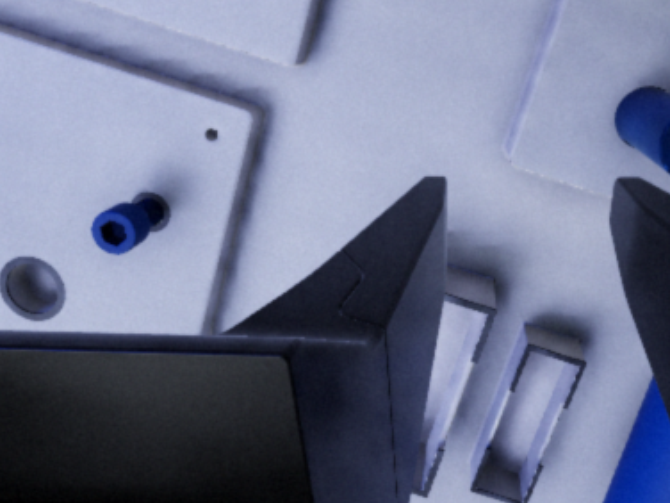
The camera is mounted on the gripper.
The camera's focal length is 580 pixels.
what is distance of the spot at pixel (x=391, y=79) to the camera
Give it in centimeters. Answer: Maybe 16.3 cm.
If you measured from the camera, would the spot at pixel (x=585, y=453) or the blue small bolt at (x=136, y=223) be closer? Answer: It's the blue small bolt at (x=136, y=223).
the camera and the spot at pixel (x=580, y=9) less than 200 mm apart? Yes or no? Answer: yes
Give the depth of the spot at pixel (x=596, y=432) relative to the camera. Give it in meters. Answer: 0.193 m from the camera.
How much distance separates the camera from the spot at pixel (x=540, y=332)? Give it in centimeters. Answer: The depth is 18.1 cm.
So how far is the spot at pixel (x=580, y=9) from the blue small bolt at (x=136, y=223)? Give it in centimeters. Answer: My estimate is 13.1 cm.
